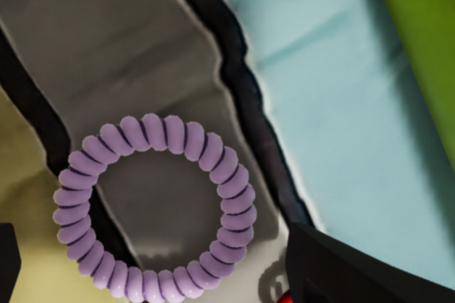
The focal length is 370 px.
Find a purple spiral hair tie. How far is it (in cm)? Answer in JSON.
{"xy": [215, 264], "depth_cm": 10.0}
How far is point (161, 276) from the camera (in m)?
0.10
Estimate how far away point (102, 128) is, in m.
0.09
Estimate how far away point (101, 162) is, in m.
0.09
